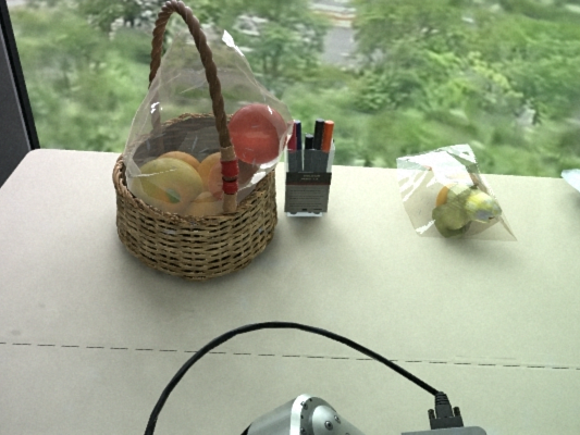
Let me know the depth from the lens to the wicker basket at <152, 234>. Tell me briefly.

713 millimeters, roughly.

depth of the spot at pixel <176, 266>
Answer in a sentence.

The camera is 724 millimeters from the spot at pixel <176, 266>.

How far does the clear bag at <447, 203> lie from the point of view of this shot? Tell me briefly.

Approximately 807 millimeters.

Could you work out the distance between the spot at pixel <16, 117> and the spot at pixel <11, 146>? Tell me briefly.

roughly 106 millimeters

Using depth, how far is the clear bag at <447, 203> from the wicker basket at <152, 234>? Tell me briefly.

About 397 millimeters.

